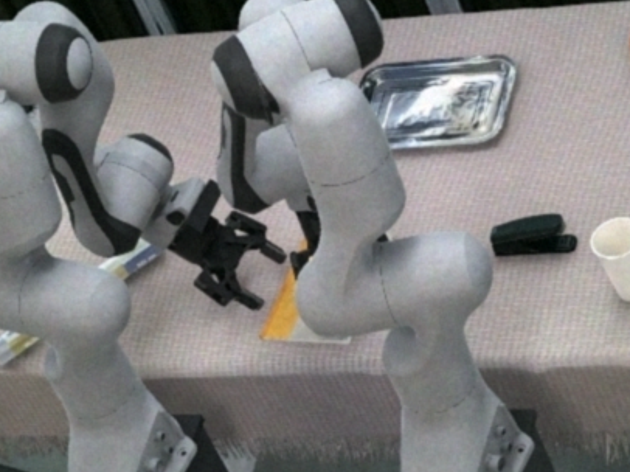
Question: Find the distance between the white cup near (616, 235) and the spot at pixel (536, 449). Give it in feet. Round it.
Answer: Approximately 1 ft

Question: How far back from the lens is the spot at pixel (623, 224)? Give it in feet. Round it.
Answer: Approximately 13 ft

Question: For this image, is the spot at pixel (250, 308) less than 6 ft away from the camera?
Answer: Nope

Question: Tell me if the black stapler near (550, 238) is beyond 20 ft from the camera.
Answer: Nope

